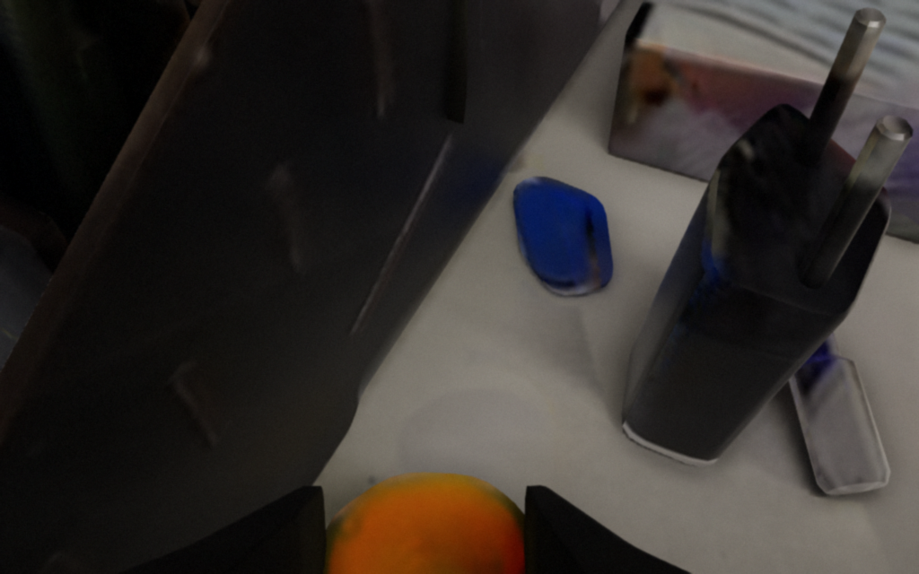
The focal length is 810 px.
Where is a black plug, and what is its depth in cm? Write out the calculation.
Location: (800, 208)
Edge pixels: (701, 199), (866, 277)
Apparent size = √((866 − 701)² + (277 − 199)²) = 183 px
Real size ≈ 2.6 cm
Depth = focal length × real size / apparent size = 810 × 2.6 / 183 = 11.5 cm
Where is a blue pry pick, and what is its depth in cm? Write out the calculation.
Location: (552, 249)
Edge pixels: (518, 240), (608, 228)
Apparent size = √((608 − 518)² + (240 − 228)²) = 91 px
Real size ≈ 2.1 cm
Depth = focal length × real size / apparent size = 810 × 2.1 / 91 = 18.7 cm
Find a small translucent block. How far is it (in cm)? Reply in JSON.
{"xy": [832, 426], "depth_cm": 14.6}
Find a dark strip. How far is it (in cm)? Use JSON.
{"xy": [459, 94], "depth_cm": 13.7}
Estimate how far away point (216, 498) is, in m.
0.118
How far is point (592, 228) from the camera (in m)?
0.189
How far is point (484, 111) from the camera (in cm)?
16.0
